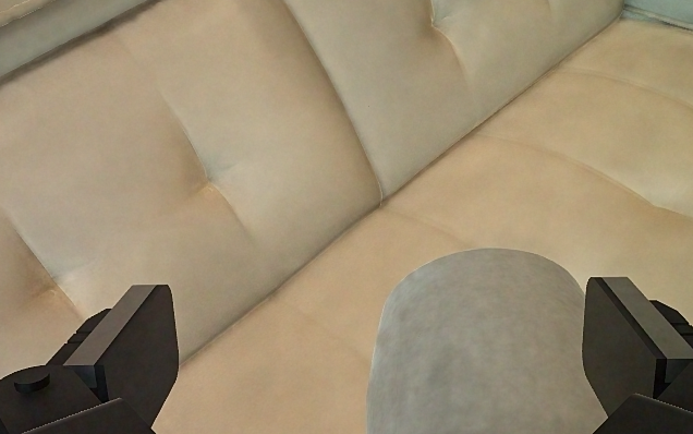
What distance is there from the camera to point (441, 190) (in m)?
0.95

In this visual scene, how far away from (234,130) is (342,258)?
0.21 meters

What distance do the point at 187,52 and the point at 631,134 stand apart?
58.8 centimetres

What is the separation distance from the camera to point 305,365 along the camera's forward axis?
2.523 feet

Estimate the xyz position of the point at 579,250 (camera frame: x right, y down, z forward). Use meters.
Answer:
(0.274, 0.039, 0.839)

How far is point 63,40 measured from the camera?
2.504 ft

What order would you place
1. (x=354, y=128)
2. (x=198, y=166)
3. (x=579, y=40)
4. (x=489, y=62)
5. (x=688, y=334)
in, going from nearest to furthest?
(x=688, y=334)
(x=198, y=166)
(x=354, y=128)
(x=489, y=62)
(x=579, y=40)

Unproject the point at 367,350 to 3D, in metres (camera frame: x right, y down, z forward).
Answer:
(0.023, 0.144, 0.771)

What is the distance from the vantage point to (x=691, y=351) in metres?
0.11

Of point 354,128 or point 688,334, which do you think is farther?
point 354,128

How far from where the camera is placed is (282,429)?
71.8cm

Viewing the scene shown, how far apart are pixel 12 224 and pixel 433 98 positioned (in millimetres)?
553

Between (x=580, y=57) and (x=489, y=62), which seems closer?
(x=489, y=62)

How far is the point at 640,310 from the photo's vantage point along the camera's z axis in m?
0.12

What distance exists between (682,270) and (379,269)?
34.0 centimetres

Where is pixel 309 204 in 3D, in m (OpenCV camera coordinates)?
(-0.045, -0.015, 0.879)

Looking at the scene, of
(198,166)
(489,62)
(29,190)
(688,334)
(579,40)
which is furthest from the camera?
(579,40)

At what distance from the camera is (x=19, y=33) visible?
723 millimetres

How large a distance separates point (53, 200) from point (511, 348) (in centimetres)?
58.5

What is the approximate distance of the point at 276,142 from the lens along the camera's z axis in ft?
2.77

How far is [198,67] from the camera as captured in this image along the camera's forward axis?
798 millimetres

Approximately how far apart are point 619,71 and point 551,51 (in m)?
0.10
